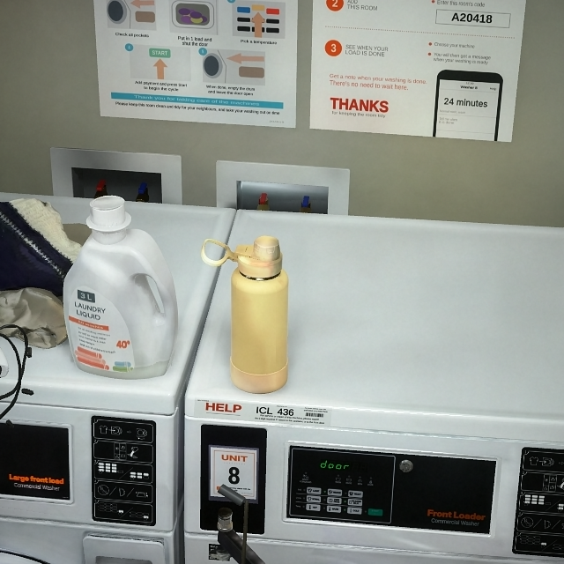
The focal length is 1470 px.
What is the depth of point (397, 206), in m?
3.025
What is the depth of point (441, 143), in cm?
294.0
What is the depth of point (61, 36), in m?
2.917
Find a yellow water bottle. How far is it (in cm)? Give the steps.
Pixel: (248, 300)
Opposite edges: (231, 330), (288, 330)
Size in pixels = 288 − 231 = 57 px
Physical size ≈ 9.1 cm
Depth = focal length × physical size / size in pixels = 1470 × 9.1 / 57 = 234.7 cm
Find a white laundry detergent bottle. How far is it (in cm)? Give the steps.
Pixel: (100, 293)
Opposite edges: (63, 292), (175, 292)
Size in pixels = 175 − 63 = 112 px
Physical size ≈ 18.0 cm
Depth = focal length × physical size / size in pixels = 1470 × 18.0 / 112 = 236.2 cm
